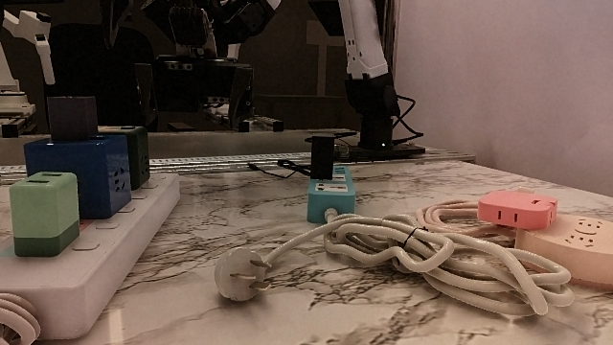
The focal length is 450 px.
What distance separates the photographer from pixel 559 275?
0.29 metres

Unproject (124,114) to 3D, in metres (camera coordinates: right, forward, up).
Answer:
(-0.827, 2.031, 0.264)

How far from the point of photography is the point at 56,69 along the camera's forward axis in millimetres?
1908

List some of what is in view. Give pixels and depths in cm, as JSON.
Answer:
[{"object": "light green usb plug", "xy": [37, 196], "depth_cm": 26.4}, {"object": "light blue power strip", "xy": [330, 193], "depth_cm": 45.2}, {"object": "black plug", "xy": [325, 143], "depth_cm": 49.9}, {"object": "pink flat plug adapter", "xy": [510, 203], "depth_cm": 38.0}, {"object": "small dark grey plug", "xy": [76, 126], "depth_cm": 34.4}]

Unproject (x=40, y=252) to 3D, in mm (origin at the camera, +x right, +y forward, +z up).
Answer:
(-162, 272, -49)

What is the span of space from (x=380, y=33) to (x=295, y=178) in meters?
1.04

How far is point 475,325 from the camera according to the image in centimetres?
27.0

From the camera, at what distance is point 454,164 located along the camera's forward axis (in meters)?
0.82

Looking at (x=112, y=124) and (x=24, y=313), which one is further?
(x=112, y=124)

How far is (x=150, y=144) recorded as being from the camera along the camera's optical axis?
3.173ft

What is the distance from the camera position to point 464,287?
29.1cm

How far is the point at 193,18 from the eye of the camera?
1.584 ft

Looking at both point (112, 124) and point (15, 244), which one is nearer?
point (15, 244)

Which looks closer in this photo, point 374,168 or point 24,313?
point 24,313

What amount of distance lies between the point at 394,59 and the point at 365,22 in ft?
1.30

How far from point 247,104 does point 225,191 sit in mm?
114

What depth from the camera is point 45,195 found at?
10.42 inches

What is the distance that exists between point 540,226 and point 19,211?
0.37m
